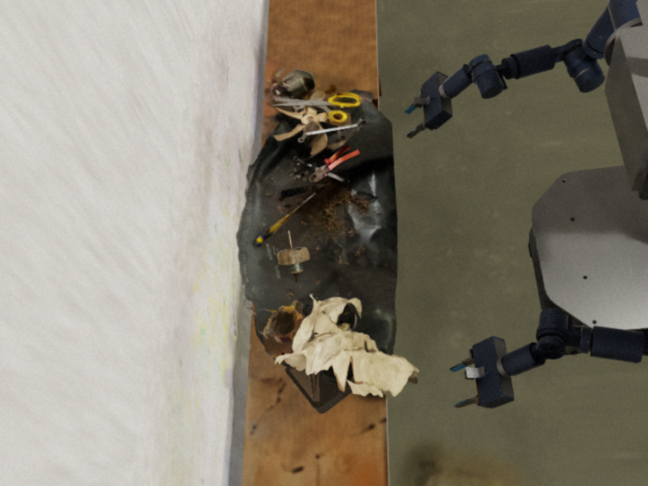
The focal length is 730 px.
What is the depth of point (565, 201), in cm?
222.8
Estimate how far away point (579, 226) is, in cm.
217.9
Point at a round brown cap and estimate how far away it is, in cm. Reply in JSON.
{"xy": [297, 256], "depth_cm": 205.3}
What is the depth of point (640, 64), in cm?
152.4
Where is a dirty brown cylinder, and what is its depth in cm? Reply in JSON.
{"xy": [280, 322], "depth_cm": 196.7}
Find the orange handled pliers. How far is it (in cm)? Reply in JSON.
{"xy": [320, 174], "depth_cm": 225.1}
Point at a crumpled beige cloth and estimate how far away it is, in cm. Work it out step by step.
Pixel: (353, 345)
Endpoints: (300, 324), (416, 372)
Span in the image = √((416 - 300)² + (372 - 324)²) = 126 px
Actual span ≈ 33.2 cm
Depth = focal length × actual span / span in the image = 730 × 33.2 / 126 = 192.3 cm
